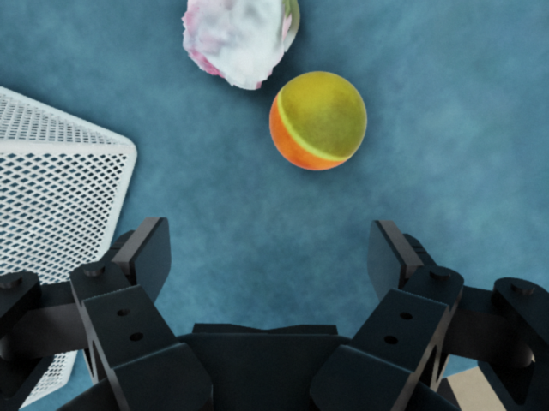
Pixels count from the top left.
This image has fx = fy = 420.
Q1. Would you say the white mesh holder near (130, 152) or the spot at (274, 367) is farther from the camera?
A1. The white mesh holder near (130, 152)

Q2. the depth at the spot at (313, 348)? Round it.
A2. 3 inches

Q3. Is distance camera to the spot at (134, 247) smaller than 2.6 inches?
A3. No

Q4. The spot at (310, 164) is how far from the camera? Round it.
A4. 8 inches

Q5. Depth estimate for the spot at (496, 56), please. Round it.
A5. 9 inches

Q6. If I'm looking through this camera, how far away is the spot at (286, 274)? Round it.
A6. 11 inches

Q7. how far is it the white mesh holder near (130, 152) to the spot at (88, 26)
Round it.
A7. 3 inches

